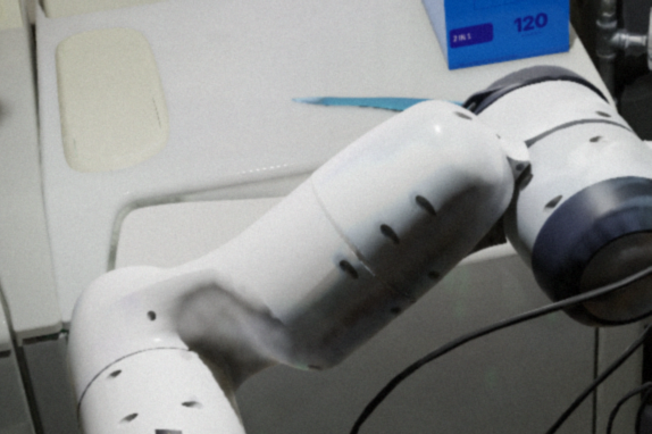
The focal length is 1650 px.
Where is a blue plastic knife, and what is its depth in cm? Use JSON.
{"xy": [329, 100], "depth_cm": 199.9}
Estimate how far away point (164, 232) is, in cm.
188.2
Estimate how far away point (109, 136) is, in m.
1.973
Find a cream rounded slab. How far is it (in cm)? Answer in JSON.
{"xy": [102, 72], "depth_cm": 209.3}
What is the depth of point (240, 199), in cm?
192.1
